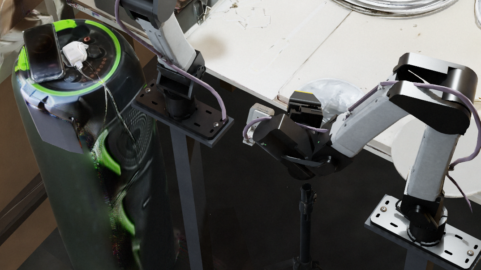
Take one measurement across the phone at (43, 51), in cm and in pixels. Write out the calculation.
Real span ≈ 7.3 cm
Opposite edges: (27, 56), (59, 48)
Span in pixels = √((59 − 27)² + (56 − 48)²) = 33 px
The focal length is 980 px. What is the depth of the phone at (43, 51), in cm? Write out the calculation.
Depth = focal length × real span ÷ span in pixels = 980 × 7.3 ÷ 33 = 216.8 cm
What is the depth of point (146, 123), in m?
2.248
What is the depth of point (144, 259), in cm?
256.1
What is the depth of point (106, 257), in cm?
251.7
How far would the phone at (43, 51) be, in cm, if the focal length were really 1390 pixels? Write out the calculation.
Depth = focal length × real span ÷ span in pixels = 1390 × 7.3 ÷ 33 = 307.5 cm
